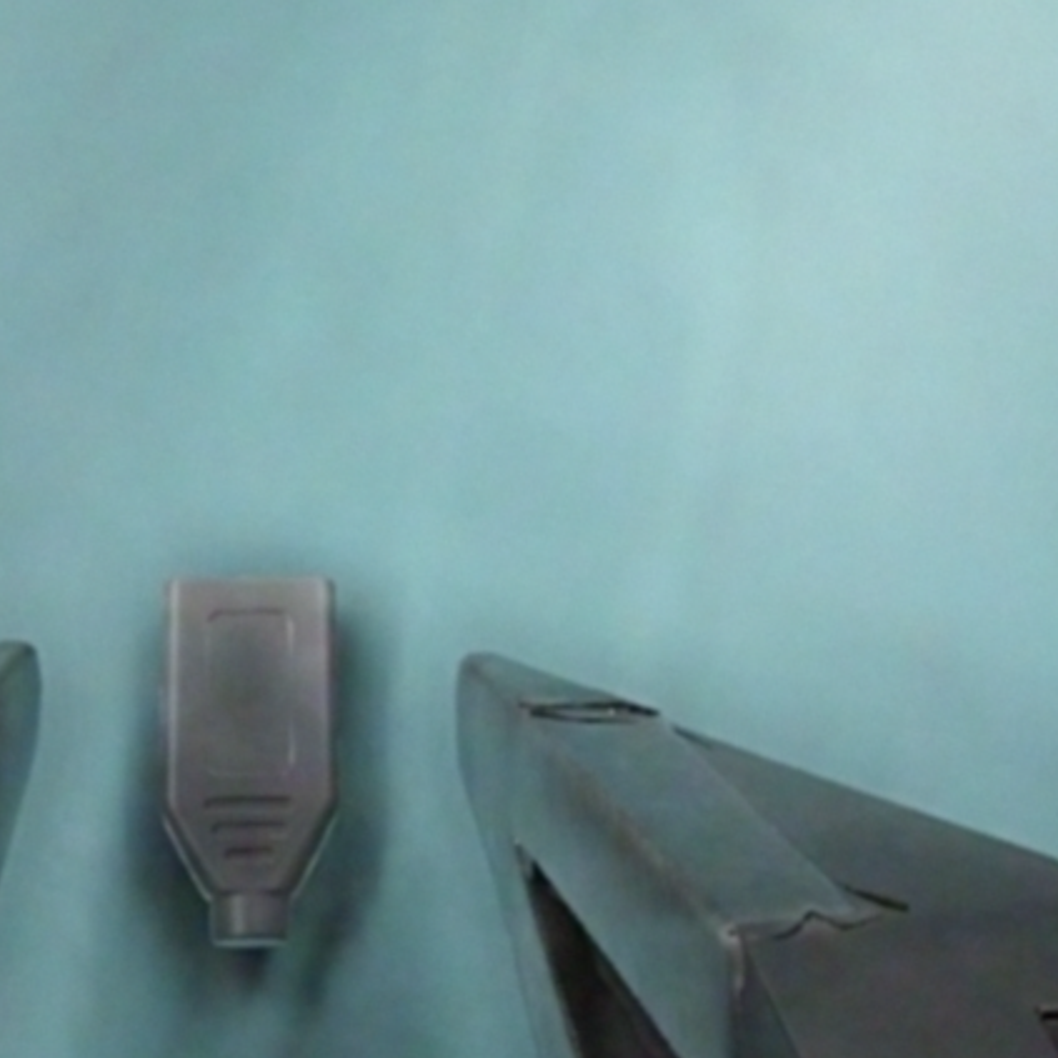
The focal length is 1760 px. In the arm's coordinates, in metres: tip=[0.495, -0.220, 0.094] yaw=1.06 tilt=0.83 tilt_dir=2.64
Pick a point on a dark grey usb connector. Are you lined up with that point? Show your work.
Dark grey usb connector: pixel (223, 711)
Where the gripper would land if lowered vertically: (249, 725)
Error right in the picture ≈ -0.003 m
Error up in the picture ≈ 0.002 m
Picture right, in the arm's axes = (cos(yaw), sin(yaw)) = (cos(1.06), sin(1.06)) = (0.489, 0.872)
Picture up, in the arm's axes = (-sin(yaw), cos(yaw)) = (-0.872, 0.489)
Move = error right × picture right + error up × picture up = -0.003 × (0.489, 0.872) + 0.002 × (-0.872, 0.489) = (-0.003, -0.002) m
New position = tip + move = (0.495, -0.220) + (-0.003, -0.002) = (0.492, -0.222) m
Length of the move = √((-0.003)² + (-0.002)²) = 0.004 m
Lined up (within 0.02 m)? 0.004 < 0.02, so yes
